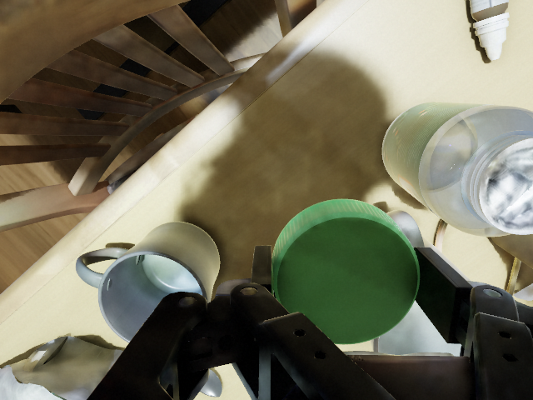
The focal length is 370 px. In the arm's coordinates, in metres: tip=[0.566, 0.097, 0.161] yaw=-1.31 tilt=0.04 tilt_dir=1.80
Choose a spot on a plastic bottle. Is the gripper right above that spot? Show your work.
Plastic bottle: pixel (454, 169)
Spot straight below the gripper: (310, 175)
Gap right in the picture ~ 0.071 m
Gap up in the picture ~ 0.033 m
Picture right, in the arm's axes = (cos(yaw), sin(yaw)) = (cos(-1.31), sin(-1.31)) = (0.258, -0.966)
Picture up, in the arm's axes = (-sin(yaw), cos(yaw)) = (0.966, 0.258)
Move = gap right * picture right + gap up * picture up = 0.071 * (0.258, -0.966) + 0.033 * (0.966, 0.258) = (0.050, -0.060) m
Target = tip + move = (0.566, 0.097) + (0.050, -0.060) = (0.616, 0.037) m
Length of the move = sqrt(0.050**2 + (-0.060)**2) = 0.078 m
Lined up (within 0.02 m)? 0.078 >= 0.02, so no
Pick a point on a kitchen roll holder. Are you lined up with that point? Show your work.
Kitchen roll holder: pixel (510, 285)
Spot straight below the gripper: (310, 175)
Gap right in the picture ~ 0.197 m
Gap up in the picture ~ -0.103 m
Picture right, in the arm's axes = (cos(yaw), sin(yaw)) = (cos(-1.31), sin(-1.31)) = (0.258, -0.966)
Picture up, in the arm's axes = (-sin(yaw), cos(yaw)) = (0.966, 0.258)
Move = gap right * picture right + gap up * picture up = 0.197 * (0.258, -0.966) + (-0.103) * (0.966, 0.258) = (-0.049, -0.217) m
Target = tip + move = (0.566, 0.097) + (-0.049, -0.217) = (0.517, -0.120) m
Length of the move = sqrt((-0.049)**2 + (-0.217)**2) = 0.222 m
Lined up (within 0.02 m)? 0.222 >= 0.02, so no
